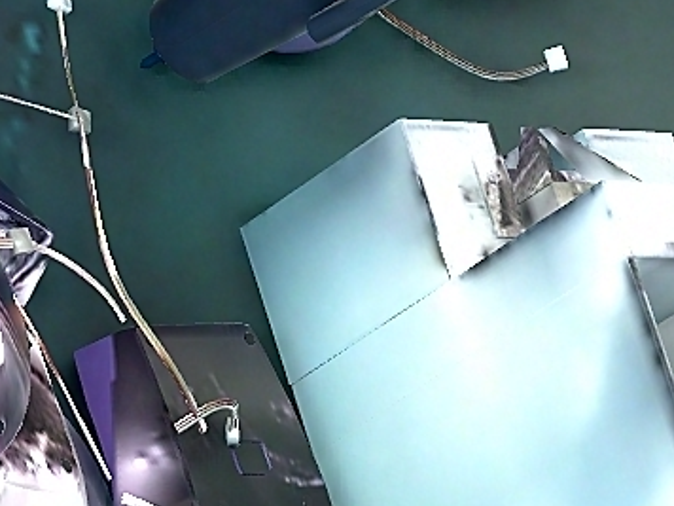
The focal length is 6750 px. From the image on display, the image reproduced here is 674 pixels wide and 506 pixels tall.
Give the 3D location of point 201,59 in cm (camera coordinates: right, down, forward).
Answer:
(-4.2, -5.9, 207.4)

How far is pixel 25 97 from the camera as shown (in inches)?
81.91

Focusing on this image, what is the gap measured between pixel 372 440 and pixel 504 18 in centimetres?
23.1

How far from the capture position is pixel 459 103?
2.219m

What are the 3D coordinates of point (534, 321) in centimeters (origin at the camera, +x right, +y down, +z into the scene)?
(5.9, 2.0, 202.7)

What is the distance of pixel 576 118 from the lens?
2257 millimetres

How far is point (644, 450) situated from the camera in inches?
78.49

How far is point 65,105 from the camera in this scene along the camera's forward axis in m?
2.091

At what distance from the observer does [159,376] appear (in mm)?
2013

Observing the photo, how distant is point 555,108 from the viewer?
2252mm

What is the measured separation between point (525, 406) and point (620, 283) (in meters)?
0.053

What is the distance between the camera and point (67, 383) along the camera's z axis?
2.036m

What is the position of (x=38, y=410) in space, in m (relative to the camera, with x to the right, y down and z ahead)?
(-0.086, 0.045, 1.945)

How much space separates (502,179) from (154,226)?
10.9cm

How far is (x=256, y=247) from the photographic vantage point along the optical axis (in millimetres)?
2113
